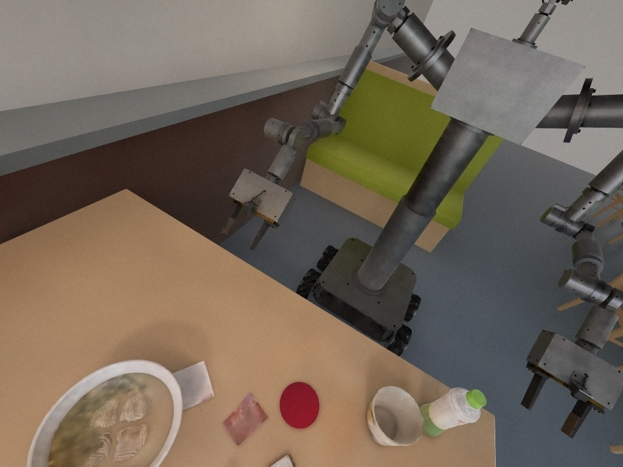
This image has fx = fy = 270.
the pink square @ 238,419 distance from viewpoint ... 57.0 cm.
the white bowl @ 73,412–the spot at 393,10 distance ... 118.2 cm.
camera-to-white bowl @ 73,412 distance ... 46.1 cm.
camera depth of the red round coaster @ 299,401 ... 62.0 cm.
